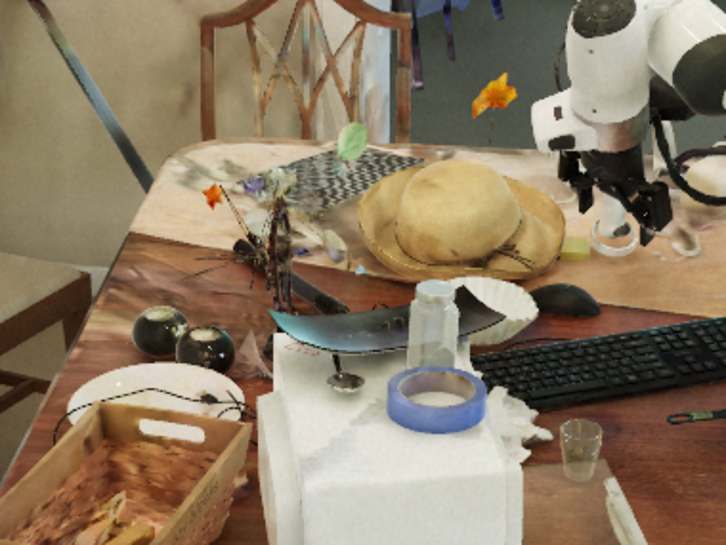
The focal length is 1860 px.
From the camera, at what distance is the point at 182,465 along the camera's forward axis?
216.2 cm

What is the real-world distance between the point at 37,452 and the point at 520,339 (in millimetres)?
693

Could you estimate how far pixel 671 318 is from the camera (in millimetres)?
2659

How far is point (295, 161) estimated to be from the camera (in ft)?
10.39

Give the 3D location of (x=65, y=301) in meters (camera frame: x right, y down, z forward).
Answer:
(-0.560, 0.054, 3.550)

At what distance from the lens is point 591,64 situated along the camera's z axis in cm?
197.3

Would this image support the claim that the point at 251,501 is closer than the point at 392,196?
Yes

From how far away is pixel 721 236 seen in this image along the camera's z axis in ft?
9.58

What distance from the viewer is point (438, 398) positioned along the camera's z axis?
2015 mm

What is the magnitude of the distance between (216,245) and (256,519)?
2.570 feet

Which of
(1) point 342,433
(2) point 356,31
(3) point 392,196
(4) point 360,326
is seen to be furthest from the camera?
(2) point 356,31

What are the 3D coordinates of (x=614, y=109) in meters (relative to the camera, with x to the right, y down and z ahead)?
(0.274, -0.177, 2.021)

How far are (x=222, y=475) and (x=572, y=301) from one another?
0.76m

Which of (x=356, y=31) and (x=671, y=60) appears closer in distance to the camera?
(x=671, y=60)

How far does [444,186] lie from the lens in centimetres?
274.6

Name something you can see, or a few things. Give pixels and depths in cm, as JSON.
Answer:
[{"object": "straw hat", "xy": [421, 209], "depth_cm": 273.4}, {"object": "blue tape roll", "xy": [405, 414], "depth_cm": 194.7}, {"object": "black keyboard", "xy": [568, 375], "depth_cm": 246.4}, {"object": "clear cup", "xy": [576, 431], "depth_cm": 226.2}, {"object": "wicker basket", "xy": [62, 492], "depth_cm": 210.0}]

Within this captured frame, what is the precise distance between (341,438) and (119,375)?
58.6cm

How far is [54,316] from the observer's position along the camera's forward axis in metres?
3.53
